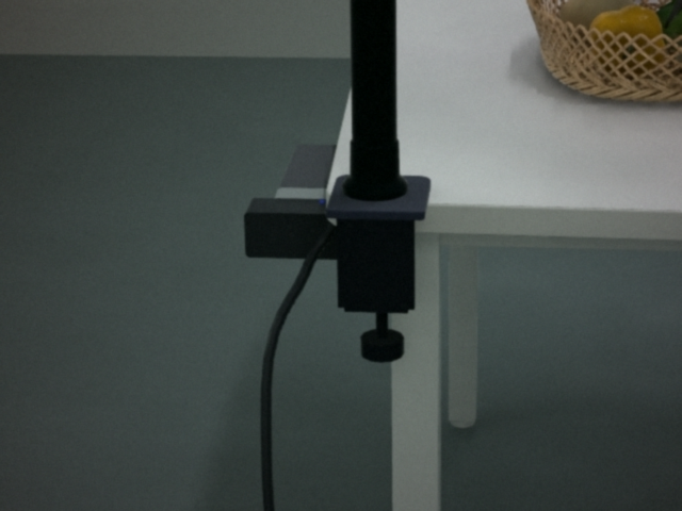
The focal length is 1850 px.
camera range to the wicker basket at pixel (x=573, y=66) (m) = 1.70
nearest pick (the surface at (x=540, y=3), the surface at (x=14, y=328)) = surface at (x=540, y=3)
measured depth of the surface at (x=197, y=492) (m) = 2.56
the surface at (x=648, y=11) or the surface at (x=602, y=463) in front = surface at (x=648, y=11)
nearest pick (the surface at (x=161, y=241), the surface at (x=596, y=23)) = surface at (x=596, y=23)
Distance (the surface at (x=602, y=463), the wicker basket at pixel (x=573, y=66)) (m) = 1.04
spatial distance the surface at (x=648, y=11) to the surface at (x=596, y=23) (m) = 0.05
